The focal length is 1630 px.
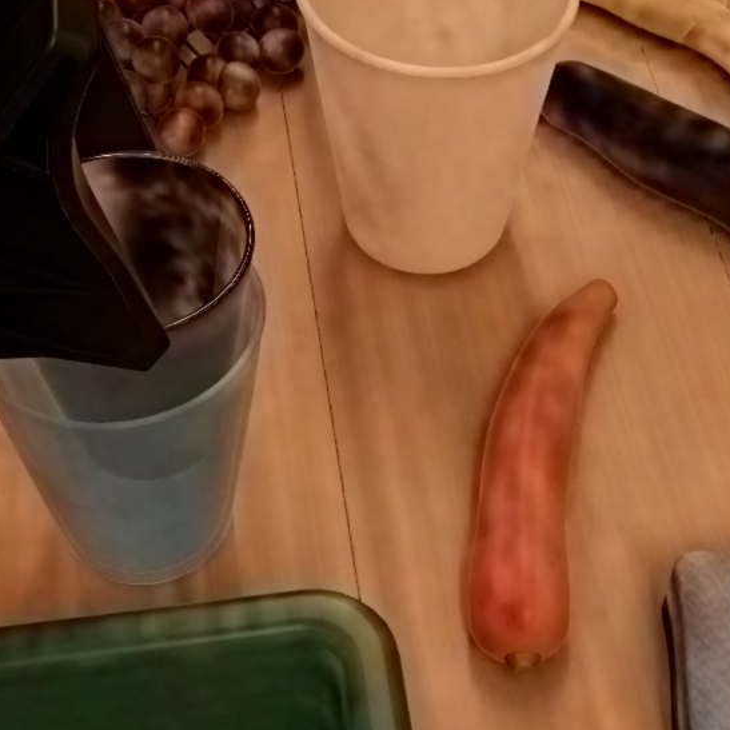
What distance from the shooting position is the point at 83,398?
433 millimetres

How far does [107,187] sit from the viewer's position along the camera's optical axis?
0.454 metres

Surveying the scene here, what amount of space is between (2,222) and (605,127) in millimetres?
299

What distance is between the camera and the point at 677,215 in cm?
60.2

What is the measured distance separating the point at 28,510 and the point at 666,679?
0.202 meters

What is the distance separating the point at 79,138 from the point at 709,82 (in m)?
0.305

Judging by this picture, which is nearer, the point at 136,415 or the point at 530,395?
the point at 136,415

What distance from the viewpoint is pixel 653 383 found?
0.551 meters

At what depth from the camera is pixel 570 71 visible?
61.3cm

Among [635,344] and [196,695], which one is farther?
[635,344]

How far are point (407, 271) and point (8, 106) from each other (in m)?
0.282

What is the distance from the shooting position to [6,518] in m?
0.516

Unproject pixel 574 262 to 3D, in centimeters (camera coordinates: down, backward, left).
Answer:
(-3.7, -58.6, -7.6)

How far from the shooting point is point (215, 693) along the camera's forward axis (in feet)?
1.380

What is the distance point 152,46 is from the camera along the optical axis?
61.2 centimetres

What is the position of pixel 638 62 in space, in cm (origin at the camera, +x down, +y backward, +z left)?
(-12.4, -65.8, -11.2)
